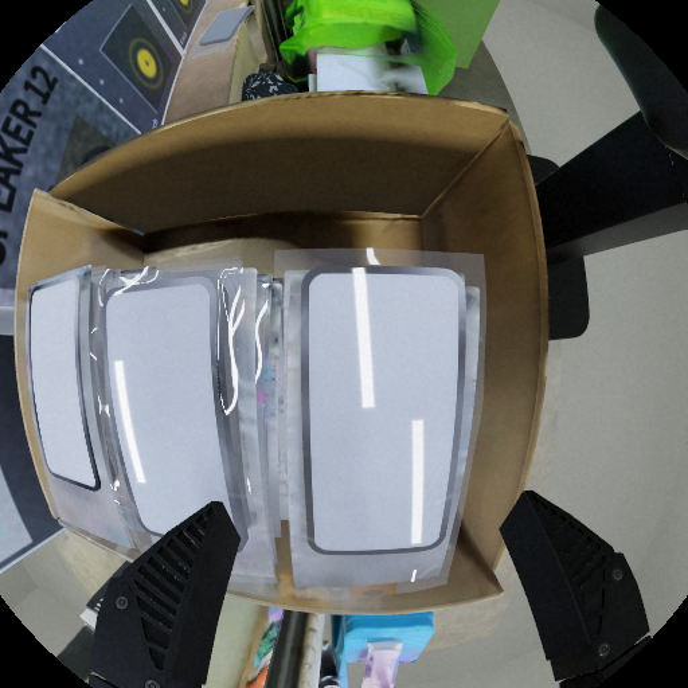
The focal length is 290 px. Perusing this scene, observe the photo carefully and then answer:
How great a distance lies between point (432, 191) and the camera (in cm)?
24.5

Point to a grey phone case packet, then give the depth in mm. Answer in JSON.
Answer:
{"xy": [217, 36], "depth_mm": 345}

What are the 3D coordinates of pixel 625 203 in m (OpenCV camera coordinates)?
(0.418, -0.208, 0.255)

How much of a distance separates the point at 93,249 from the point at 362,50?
964mm

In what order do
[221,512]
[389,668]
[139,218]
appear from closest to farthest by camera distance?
[221,512] → [139,218] → [389,668]

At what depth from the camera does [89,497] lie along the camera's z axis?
0.14 m

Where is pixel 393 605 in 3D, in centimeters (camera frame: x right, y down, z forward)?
(3.0, 16.2, 13.0)

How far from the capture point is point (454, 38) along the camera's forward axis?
0.71 m

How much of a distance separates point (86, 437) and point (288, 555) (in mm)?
171

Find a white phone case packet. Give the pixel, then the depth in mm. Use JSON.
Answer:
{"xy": [167, 397], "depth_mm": 130}

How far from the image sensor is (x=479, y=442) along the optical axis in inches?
7.91

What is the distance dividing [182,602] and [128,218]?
37.2 cm

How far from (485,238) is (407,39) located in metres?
0.94

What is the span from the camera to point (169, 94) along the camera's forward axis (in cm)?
36.0

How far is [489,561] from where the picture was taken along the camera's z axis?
0.499ft

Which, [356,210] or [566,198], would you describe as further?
[566,198]

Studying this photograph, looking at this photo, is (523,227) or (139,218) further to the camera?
(139,218)

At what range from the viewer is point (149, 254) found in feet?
1.05

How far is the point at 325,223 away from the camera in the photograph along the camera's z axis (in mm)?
317
